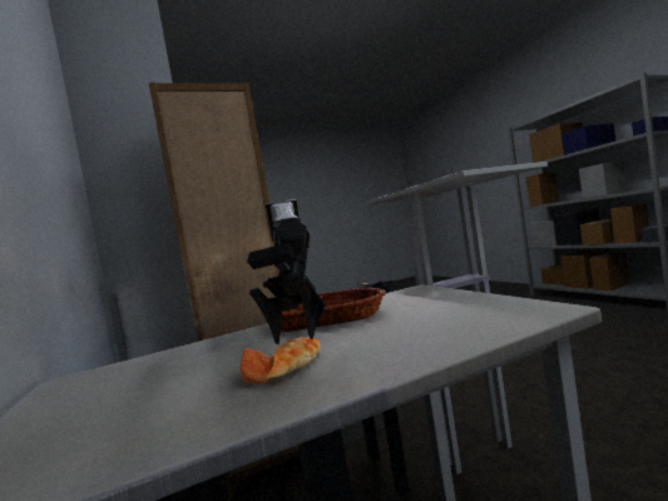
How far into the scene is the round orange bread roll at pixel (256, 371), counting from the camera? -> around 0.65 meters
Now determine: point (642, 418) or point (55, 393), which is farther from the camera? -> point (642, 418)
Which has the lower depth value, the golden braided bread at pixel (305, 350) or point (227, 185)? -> the golden braided bread at pixel (305, 350)
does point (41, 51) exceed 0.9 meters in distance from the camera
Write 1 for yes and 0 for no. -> 1
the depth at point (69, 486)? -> around 0.43 meters
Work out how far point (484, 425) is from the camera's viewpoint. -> around 1.72 meters
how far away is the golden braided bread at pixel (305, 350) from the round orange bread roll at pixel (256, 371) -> around 0.10 meters
